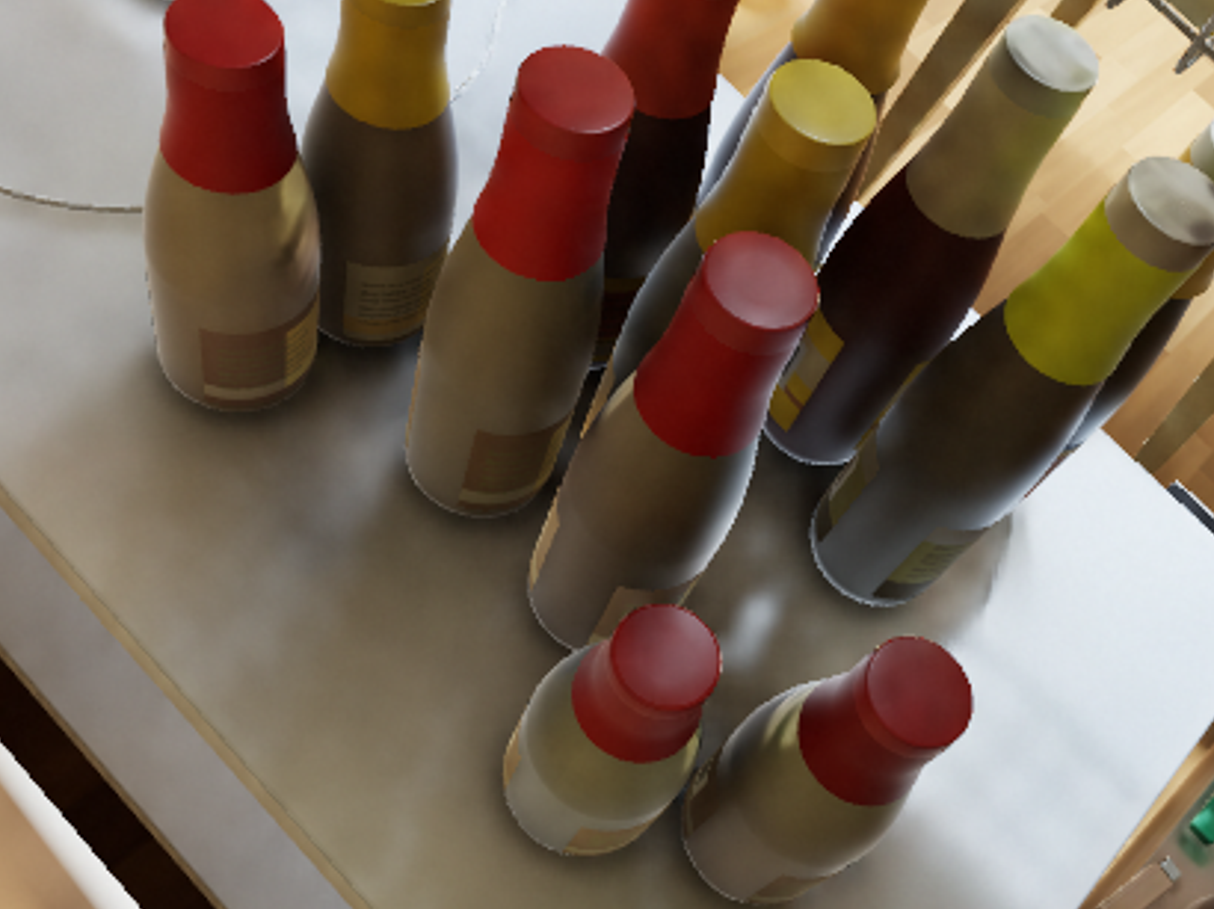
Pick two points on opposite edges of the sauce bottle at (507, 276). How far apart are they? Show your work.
Actual span ≈ 5.0 cm
Opposite edges: (444, 261), (601, 300)
Apparent span = √((601 − 444)² + (300 − 261)²) = 162 px
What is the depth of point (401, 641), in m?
0.476
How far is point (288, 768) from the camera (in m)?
0.444
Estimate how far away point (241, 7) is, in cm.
37.5
